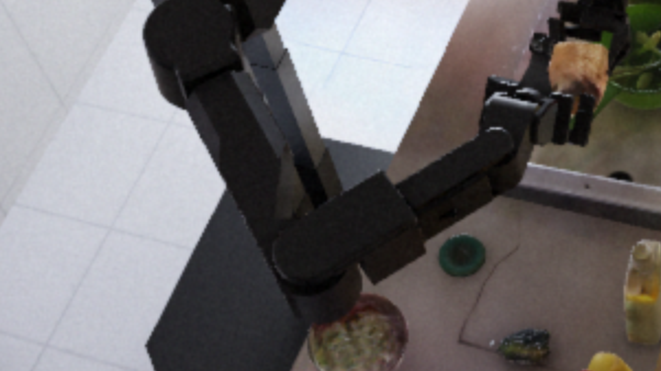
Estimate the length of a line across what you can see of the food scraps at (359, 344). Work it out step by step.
Physical size ≈ 12.4 cm
Edges: (322, 368), (399, 319)
Size in the image = √((399 − 322)² + (368 − 319)²) = 91 px
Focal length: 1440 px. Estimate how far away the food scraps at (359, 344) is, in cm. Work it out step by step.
Distance = focal length × physical size / size in the image = 1440 × 12.4 / 91 = 196.2 cm
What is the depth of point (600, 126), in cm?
233.5
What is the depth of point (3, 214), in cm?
329.8
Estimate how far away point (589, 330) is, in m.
2.008
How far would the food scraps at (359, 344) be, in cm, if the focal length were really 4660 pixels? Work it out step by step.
Distance = focal length × physical size / size in the image = 4660 × 12.4 / 91 = 635.0 cm
